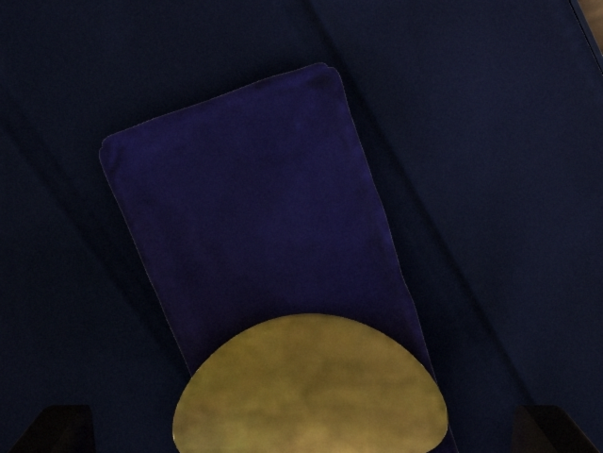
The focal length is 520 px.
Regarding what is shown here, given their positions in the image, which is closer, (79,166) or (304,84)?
(304,84)

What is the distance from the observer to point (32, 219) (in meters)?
0.133

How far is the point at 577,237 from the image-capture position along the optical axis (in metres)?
0.133

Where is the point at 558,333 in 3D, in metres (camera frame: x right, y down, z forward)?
(0.068, 0.028, 0.139)

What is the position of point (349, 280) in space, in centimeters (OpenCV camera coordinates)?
(1.0, 1.1, 10.5)

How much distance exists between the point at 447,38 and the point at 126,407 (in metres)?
0.126

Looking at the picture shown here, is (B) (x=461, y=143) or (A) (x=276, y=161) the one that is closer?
(A) (x=276, y=161)

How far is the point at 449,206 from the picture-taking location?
0.433 ft

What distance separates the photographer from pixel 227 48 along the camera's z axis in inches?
4.87

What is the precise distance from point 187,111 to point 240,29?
0.035 metres

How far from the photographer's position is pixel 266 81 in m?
0.097

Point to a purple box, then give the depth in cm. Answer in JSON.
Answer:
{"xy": [220, 257], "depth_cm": 10.4}

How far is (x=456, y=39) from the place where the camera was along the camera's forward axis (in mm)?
123

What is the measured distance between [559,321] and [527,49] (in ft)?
0.229

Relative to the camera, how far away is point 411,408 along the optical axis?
10.1 cm

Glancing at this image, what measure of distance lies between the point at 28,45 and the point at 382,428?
4.60 inches

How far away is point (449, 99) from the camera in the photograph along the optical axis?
12.6cm
